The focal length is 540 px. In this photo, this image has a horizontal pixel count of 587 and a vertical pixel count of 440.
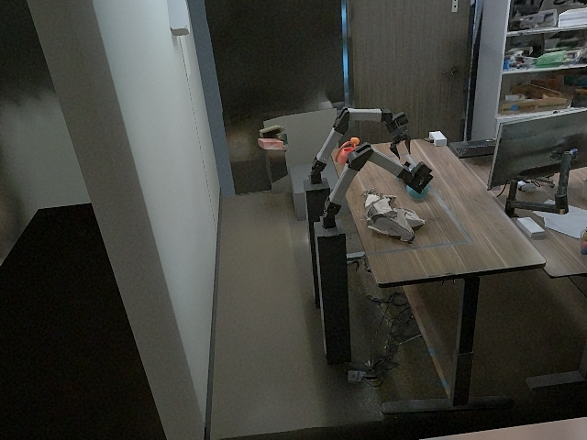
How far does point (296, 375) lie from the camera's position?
301.2cm

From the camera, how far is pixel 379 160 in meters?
2.495

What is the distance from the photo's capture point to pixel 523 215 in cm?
274.1

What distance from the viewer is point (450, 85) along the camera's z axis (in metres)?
4.617

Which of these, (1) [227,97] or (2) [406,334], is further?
(1) [227,97]

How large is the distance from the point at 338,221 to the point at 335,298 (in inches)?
16.41

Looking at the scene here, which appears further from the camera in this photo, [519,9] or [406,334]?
[519,9]

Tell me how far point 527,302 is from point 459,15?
7.804 feet

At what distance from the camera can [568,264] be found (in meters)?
2.364

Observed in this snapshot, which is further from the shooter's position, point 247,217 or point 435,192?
point 247,217

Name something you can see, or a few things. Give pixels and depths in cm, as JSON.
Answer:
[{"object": "scarf", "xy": [384, 225], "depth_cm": 255.9}, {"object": "laptop", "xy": [464, 148], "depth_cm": 347.7}, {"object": "white flat box", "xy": [533, 226], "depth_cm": 259.0}]

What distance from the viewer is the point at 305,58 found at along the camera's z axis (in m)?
4.367

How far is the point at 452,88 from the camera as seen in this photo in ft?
15.194

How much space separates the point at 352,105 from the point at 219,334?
232.1 cm

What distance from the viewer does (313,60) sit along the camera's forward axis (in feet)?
14.382

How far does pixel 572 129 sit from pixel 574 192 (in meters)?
0.371

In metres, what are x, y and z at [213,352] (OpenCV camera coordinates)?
(-0.475, 0.784, 3.168)

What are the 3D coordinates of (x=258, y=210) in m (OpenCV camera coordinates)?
(-0.309, -0.084, 4.687)
